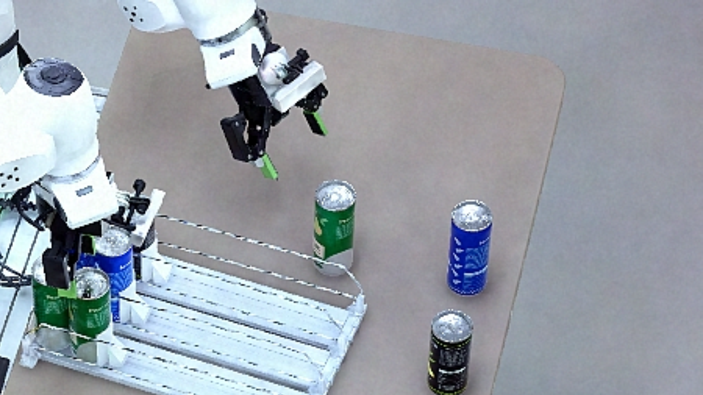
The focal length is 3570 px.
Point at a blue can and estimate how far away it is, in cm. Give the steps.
Position in the image: (477, 241)
Endpoints: (448, 246), (488, 249)
Size in the image = sqrt((488 - 448)**2 + (249 - 246)**2) = 40 px
Actual size ~ 5.1 cm
Distance from the camera = focal length * actual size / size in the image = 3570 * 5.1 / 40 = 455.2 cm
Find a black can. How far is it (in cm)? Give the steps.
Position in the image: (455, 323)
Endpoints: (429, 352), (470, 355)
Size in the image = sqrt((470 - 429)**2 + (355 - 352)**2) = 41 px
Actual size ~ 5.1 cm
Distance from the camera = focal length * actual size / size in the image = 3570 * 5.1 / 41 = 444.1 cm
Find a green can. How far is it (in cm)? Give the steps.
Position in the image: (335, 224)
Endpoints: (314, 222), (354, 224)
Size in the image = sqrt((354 - 314)**2 + (224 - 222)**2) = 40 px
Actual size ~ 5.2 cm
Distance from the camera = focal length * actual size / size in the image = 3570 * 5.2 / 40 = 464.1 cm
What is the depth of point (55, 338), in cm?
453.2
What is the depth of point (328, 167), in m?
4.771
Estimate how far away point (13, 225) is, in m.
4.898
